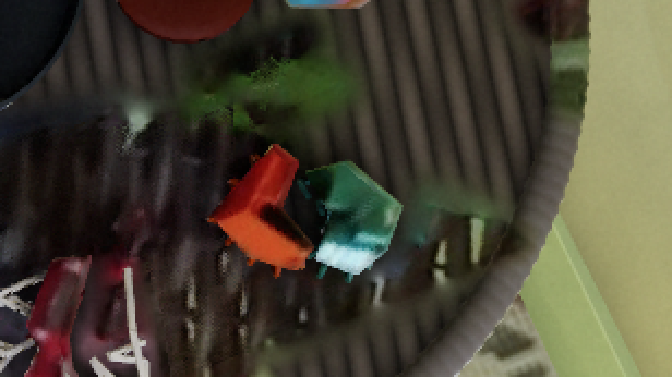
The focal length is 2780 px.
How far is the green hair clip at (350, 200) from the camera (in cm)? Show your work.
Real size ≈ 5.1 cm
Edge pixels: (345, 161), (361, 272)
Apparent size = √((361 - 345)² + (272 - 161)²) = 112 px
Depth = focal length × real size / apparent size = 2780 × 5.1 / 112 = 126.6 cm
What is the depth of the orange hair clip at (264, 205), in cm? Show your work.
Real size ≈ 4.7 cm
Edge pixels: (234, 178), (311, 248)
Apparent size = √((311 - 234)² + (248 - 178)²) = 104 px
Depth = focal length × real size / apparent size = 2780 × 4.7 / 104 = 125.6 cm
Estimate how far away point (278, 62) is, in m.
1.30
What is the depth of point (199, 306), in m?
1.26
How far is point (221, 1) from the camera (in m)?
1.30
